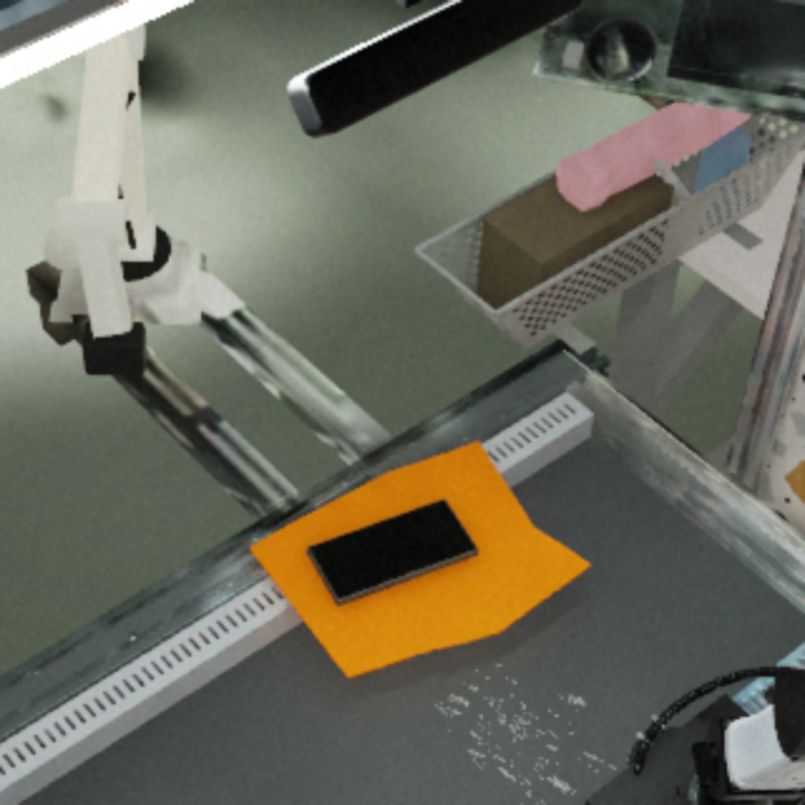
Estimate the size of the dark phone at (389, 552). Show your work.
Actual span: about 15.6 cm
Edge pixels: (320, 578), (462, 526)
Span in pixels = sqrt((462 - 320)^2 + (578 - 526)^2) = 151 px
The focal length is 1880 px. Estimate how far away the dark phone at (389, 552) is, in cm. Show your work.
Distance from the camera = focal length * actual span / span in pixels = 1880 * 15.6 / 151 = 194.2 cm
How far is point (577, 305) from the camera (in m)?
2.070
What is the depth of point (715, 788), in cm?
155.5
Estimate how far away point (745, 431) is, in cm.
188.6
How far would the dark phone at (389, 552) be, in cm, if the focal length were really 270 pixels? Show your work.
Distance from the camera = focal length * actual span / span in pixels = 270 * 15.6 / 151 = 27.9 cm
